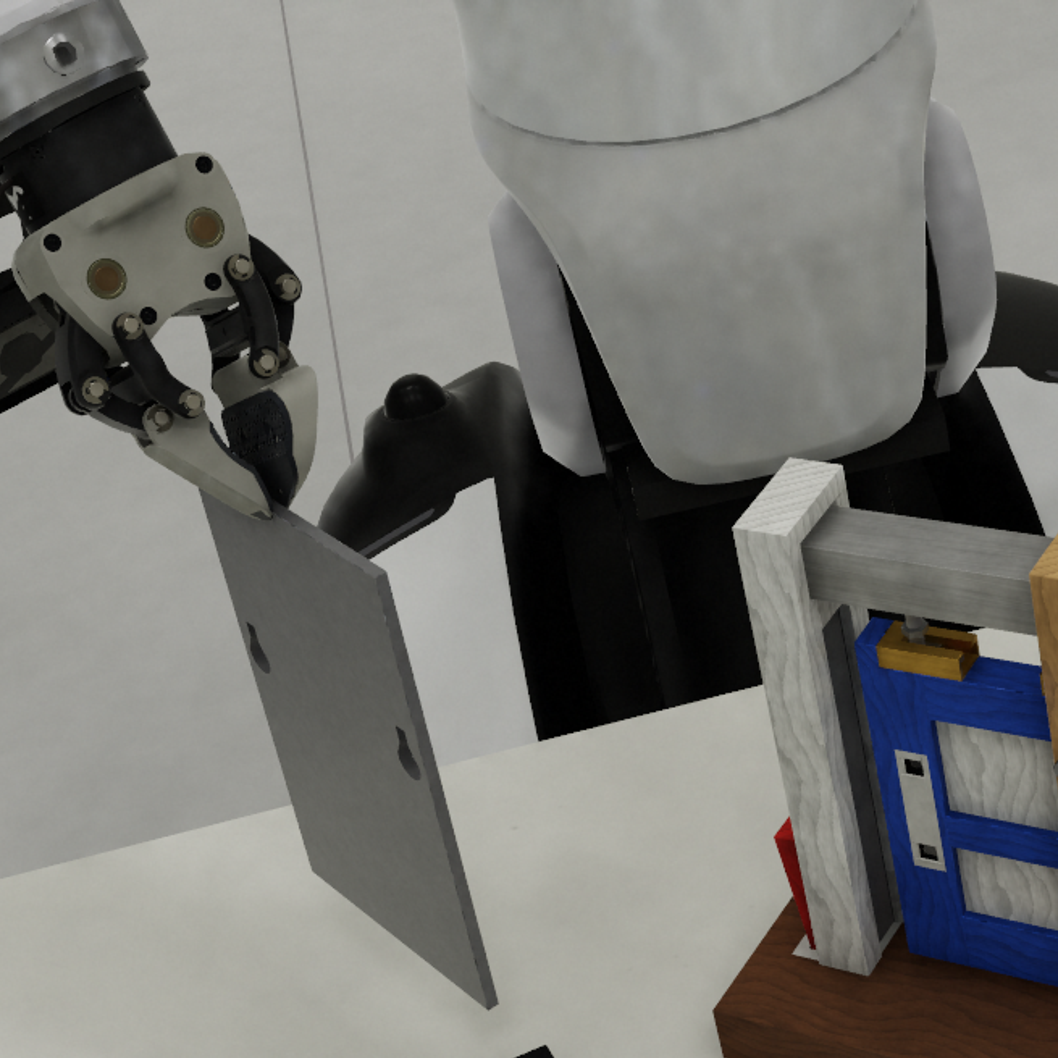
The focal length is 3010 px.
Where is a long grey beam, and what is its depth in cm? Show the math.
Pixel: (832, 558)
Opposite edges: (914, 615), (929, 520)
Apparent size = √((929 − 914)² + (615 − 520)²) = 96 px
Actual size ≈ 3.1 cm
Distance from the camera = focal length × actual size ÷ apparent size = 3010 × 3.1 ÷ 96 = 97.2 cm
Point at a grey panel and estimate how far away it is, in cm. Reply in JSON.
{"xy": [343, 612], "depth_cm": 101.5}
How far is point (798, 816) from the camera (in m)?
1.05
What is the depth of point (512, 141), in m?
1.43
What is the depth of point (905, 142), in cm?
139.8
